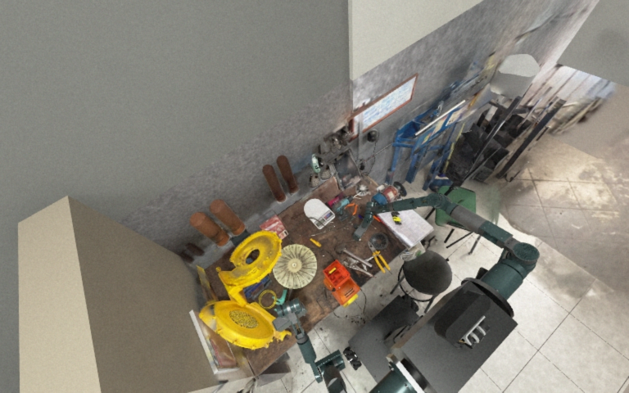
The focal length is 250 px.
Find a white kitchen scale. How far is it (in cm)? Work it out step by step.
Pixel: (323, 216)
Edges: (307, 201), (328, 223)
Apparent span = √((328 − 307)² + (223 − 201)²) = 30 px
Physical span ≈ 20.6 cm
Distance = focal length × physical span / apparent span = 250 × 20.6 / 30 = 171.7 cm
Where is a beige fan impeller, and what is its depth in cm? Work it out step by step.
Pixel: (289, 275)
Edges: (287, 287), (304, 246)
Apparent span = √((304 − 287)² + (287 − 246)²) = 44 px
Physical span ≈ 26.4 cm
Distance = focal length × physical span / apparent span = 250 × 26.4 / 44 = 150.0 cm
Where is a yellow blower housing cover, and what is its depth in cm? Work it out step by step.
Pixel: (273, 245)
Edges: (227, 292), (272, 231)
Apparent span = √((272 − 227)² + (292 − 231)²) = 76 px
Physical span ≈ 40.5 cm
Distance = focal length × physical span / apparent span = 250 × 40.5 / 76 = 133.2 cm
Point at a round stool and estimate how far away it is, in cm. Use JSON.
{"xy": [425, 273], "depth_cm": 167.8}
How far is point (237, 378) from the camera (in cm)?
104.8
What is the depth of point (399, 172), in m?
2.535
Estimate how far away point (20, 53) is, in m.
0.578
